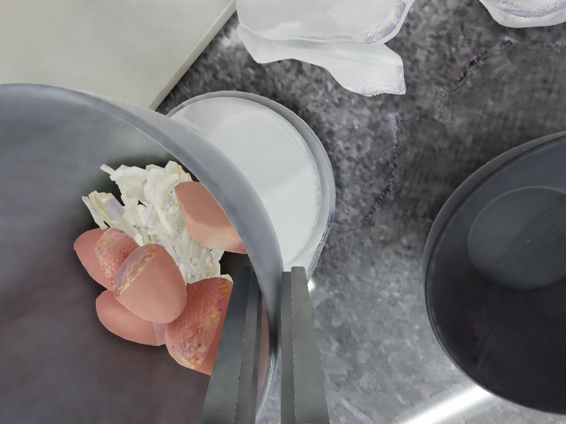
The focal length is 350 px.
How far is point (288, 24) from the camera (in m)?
0.187
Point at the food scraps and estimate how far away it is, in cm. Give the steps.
Position in the image: (201, 255)
Edge pixels: (148, 172), (187, 264)
Size in the image = √((187 - 148)² + (264 - 172)²) = 100 px
Physical size ≈ 4.6 cm
Depth = focal length × physical size / size in the image = 350 × 4.6 / 100 = 16.1 cm
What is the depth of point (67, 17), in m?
0.261
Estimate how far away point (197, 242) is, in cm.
16.3
